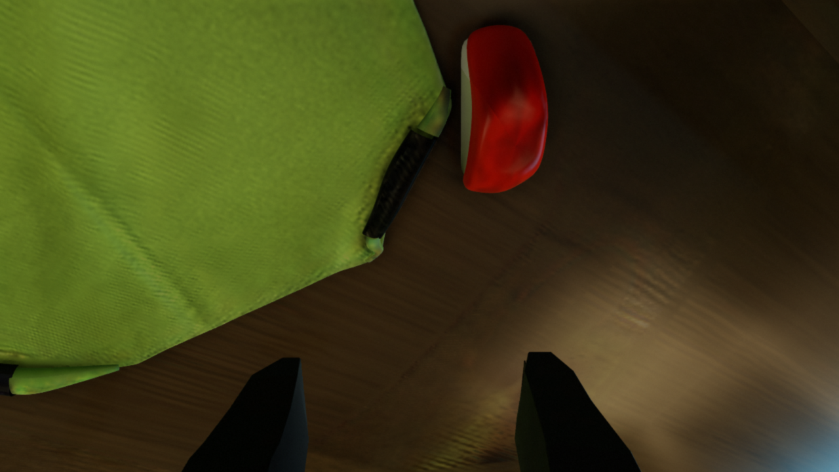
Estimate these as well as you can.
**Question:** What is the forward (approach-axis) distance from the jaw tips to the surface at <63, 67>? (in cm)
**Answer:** 9

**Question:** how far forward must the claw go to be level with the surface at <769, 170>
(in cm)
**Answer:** 14

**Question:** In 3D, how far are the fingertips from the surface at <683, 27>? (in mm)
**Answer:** 179

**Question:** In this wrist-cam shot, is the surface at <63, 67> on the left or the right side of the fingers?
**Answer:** left

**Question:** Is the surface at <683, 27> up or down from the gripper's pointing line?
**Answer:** up

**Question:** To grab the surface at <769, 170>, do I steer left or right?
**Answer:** right

